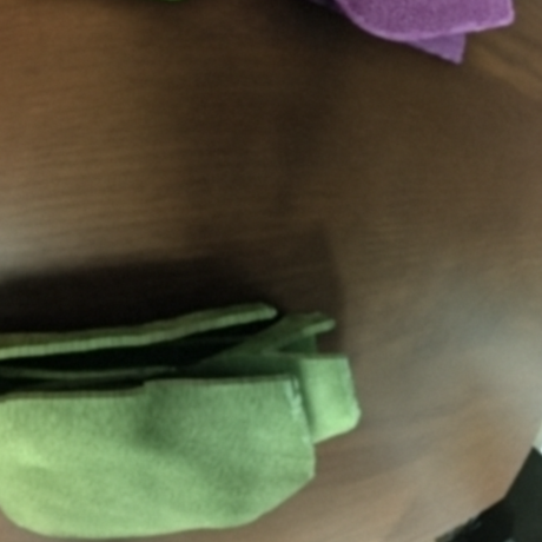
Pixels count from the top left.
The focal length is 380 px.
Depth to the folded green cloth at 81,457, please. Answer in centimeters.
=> 10.4 centimeters
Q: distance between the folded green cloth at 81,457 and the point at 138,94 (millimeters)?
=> 134 millimeters
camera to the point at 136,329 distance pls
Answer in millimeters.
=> 117 millimeters
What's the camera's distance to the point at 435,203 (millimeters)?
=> 191 millimeters
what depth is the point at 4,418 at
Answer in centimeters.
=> 8.6 centimeters
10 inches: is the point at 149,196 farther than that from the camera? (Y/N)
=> N
